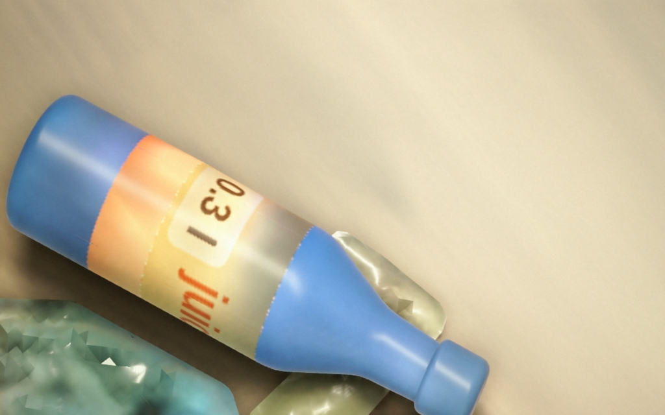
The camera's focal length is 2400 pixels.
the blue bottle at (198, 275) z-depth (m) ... 0.539
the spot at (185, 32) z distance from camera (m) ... 0.588
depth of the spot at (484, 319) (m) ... 0.570
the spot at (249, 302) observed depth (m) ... 0.538
